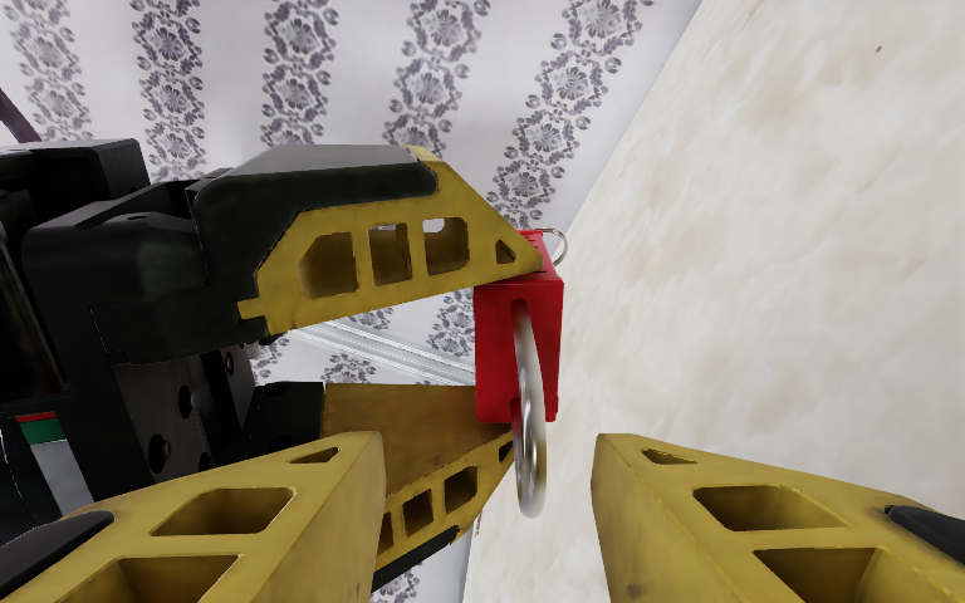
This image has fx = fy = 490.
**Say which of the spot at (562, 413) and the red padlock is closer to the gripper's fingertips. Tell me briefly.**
Go with the red padlock.

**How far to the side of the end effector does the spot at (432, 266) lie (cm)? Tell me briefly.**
My estimate is 1.2 centimeters to the left.

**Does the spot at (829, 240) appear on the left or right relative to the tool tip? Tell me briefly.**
right

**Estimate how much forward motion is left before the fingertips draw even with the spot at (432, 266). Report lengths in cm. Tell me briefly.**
3.0 centimeters.

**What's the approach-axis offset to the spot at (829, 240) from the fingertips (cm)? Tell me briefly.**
That'd be 12.0 centimeters.

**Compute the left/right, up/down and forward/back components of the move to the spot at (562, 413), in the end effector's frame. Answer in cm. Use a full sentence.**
It's 6.4 centimeters to the right, 19.5 centimeters down and 26.0 centimeters forward.

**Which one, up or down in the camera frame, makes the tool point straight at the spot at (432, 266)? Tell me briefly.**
It's up.

